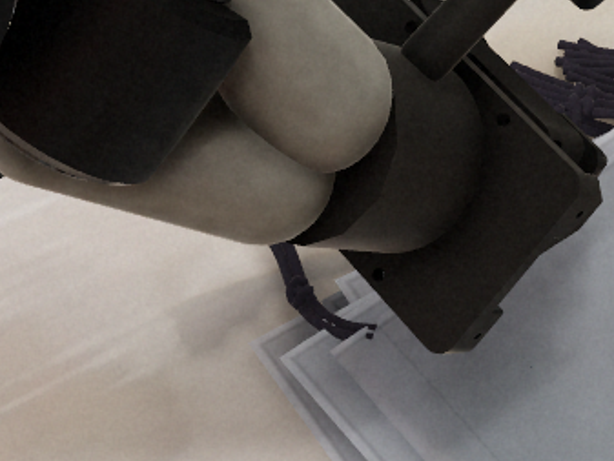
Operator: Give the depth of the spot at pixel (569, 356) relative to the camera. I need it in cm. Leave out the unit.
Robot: 53.1
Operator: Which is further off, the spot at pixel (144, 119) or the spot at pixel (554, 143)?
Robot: spot at pixel (554, 143)
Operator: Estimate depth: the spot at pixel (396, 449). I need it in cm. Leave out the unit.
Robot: 52.1
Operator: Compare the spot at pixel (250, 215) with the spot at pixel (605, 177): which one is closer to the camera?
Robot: spot at pixel (250, 215)
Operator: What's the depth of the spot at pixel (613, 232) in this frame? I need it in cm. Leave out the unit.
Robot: 55.4
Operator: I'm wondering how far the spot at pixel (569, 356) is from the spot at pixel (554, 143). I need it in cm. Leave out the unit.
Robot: 10.5
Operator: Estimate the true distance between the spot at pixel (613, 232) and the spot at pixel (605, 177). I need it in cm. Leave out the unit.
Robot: 2.2
